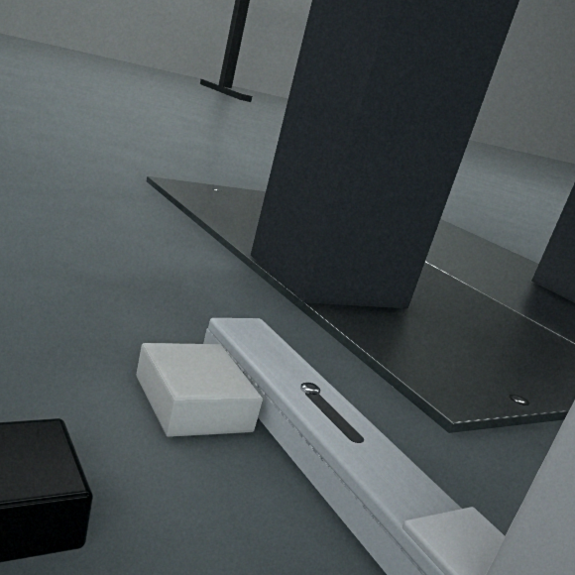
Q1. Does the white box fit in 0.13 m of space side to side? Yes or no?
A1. Yes.

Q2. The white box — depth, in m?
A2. 0.419 m.

